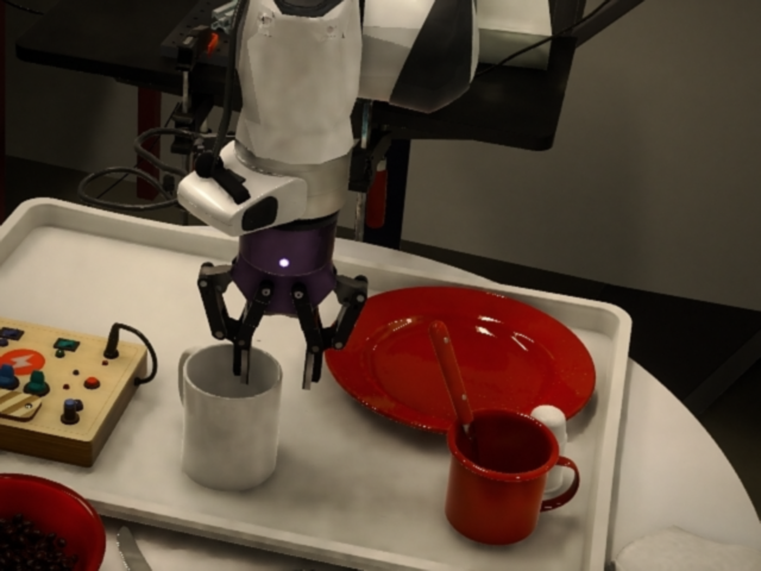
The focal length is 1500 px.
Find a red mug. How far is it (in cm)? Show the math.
Location: (515, 481)
Endpoints: (510, 544), (515, 410)
Size in pixels = sqrt((515 - 510)^2 + (544 - 410)^2) = 134 px
Actual size: about 11.0 cm
Distance from the camera = focal length * actual size / size in pixels = 1500 * 11.0 / 134 = 123.1 cm
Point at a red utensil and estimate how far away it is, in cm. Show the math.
Location: (464, 415)
Endpoints: (434, 321), (479, 455)
Size in pixels = sqrt((479 - 434)^2 + (455 - 321)^2) = 141 px
Actual size: about 12.0 cm
Distance from the camera = focal length * actual size / size in pixels = 1500 * 12.0 / 141 = 127.7 cm
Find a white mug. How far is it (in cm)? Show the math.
Location: (232, 409)
Endpoints: (183, 416), (280, 416)
Size in pixels = 280 - 183 = 97 px
Actual size: about 8.0 cm
Distance from the camera = focal length * actual size / size in pixels = 1500 * 8.0 / 97 = 123.7 cm
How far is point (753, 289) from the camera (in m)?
2.992
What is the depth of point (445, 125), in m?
1.579
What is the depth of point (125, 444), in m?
1.291
